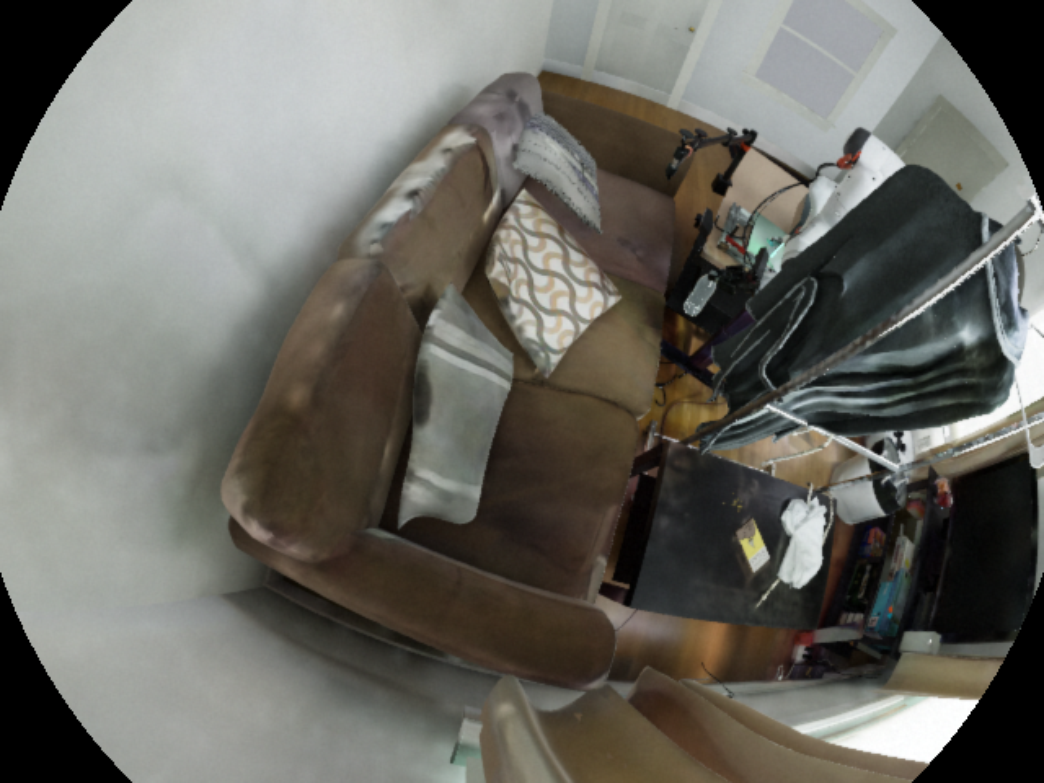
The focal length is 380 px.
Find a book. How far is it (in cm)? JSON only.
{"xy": [756, 547], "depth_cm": 106.8}
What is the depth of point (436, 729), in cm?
64.6
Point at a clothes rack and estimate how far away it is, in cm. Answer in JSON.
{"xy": [938, 289], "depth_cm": 31.4}
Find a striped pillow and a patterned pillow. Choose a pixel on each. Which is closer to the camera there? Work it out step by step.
Striped pillow: at (464, 364), depth ≈ 101.6 cm
Patterned pillow: at (550, 287), depth ≈ 117.1 cm
Compare the depths: 101.6 < 117.1
Answer: striped pillow
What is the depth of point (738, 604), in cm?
100.6
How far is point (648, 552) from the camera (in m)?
1.05
